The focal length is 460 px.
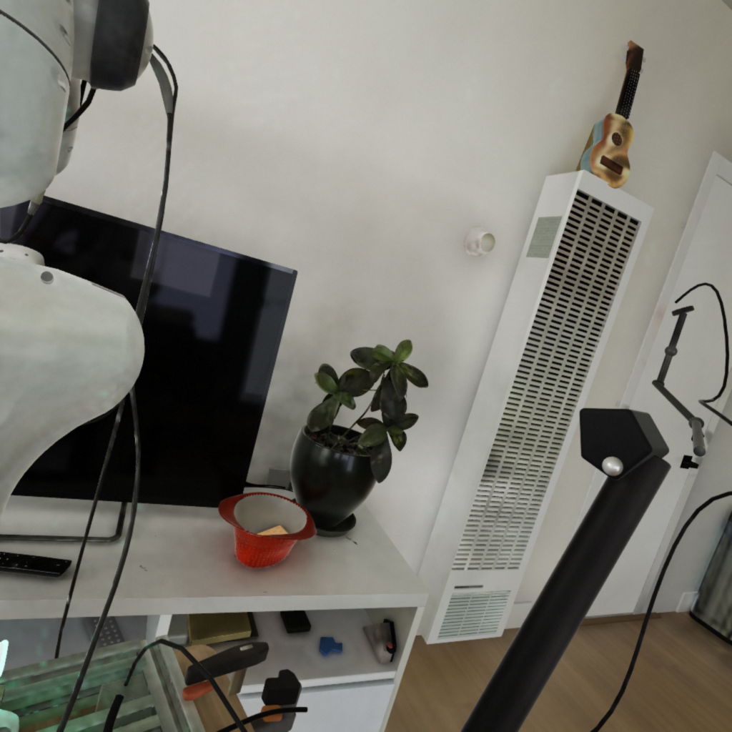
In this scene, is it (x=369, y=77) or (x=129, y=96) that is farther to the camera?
(x=369, y=77)

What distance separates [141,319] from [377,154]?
0.999 metres

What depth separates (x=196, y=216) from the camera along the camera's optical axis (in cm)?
113.9

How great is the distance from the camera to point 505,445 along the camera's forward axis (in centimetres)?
154.9

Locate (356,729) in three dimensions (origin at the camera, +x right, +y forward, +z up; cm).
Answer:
(-2.2, 104.4, -81.9)

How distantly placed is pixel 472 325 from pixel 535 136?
2.055 feet

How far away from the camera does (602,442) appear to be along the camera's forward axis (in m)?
0.354

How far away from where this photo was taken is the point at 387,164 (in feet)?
4.260

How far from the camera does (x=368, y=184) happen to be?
1291 mm

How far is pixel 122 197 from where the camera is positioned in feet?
3.505

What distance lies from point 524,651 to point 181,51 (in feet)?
4.180

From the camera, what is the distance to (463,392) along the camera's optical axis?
63.24 inches

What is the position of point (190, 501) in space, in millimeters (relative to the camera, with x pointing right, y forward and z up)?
(-399, 1054, -308)

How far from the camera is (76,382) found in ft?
1.000

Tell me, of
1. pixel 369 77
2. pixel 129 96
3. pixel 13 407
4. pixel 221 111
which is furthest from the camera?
pixel 369 77

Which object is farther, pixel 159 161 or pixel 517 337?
pixel 517 337

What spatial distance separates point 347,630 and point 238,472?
48.3 cm
